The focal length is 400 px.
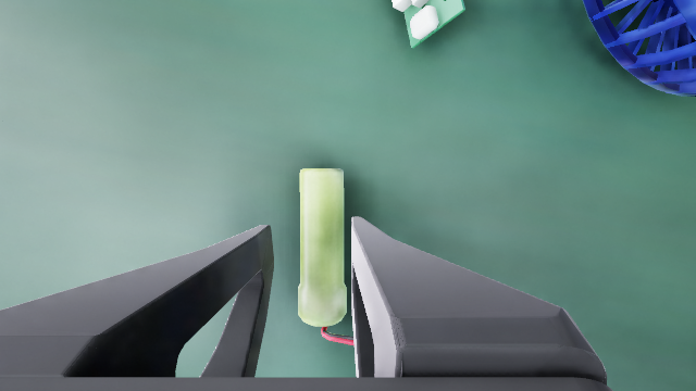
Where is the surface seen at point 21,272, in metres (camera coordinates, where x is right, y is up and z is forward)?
(-0.110, -0.026, 0.136)

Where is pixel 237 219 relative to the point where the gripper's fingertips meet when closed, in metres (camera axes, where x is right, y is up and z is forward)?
(-0.027, 0.005, 0.018)

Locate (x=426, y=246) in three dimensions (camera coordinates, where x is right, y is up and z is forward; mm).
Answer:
(27, -17, 136)

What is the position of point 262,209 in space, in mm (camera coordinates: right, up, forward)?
(-29, -5, 136)

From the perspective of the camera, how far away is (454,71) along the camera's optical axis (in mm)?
134

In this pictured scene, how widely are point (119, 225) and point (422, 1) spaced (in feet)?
0.40

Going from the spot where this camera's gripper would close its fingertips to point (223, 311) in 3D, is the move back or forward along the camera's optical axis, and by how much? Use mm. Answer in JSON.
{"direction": "forward", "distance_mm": 19}

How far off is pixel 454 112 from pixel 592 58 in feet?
0.16

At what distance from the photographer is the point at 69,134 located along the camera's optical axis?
13.5 centimetres

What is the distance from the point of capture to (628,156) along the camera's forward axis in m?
0.14

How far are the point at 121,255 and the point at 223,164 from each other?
0.05m

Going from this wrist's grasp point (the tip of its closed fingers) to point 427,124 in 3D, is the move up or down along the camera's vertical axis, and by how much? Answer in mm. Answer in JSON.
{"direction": "up", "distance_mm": 37}

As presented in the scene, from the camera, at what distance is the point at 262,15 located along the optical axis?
0.439 ft

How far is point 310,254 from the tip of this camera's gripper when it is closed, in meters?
0.007

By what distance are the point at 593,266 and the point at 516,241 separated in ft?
0.09

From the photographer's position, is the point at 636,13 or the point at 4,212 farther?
the point at 4,212

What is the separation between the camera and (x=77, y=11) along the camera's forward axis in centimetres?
13.4

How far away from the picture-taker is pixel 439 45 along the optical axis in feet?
0.44

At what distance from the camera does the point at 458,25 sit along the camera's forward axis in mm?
134

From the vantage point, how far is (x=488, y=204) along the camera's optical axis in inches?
5.34

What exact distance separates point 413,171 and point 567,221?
0.05 meters

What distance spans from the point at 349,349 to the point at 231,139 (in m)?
0.08

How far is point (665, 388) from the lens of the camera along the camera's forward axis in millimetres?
137

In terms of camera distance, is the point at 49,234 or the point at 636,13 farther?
the point at 49,234
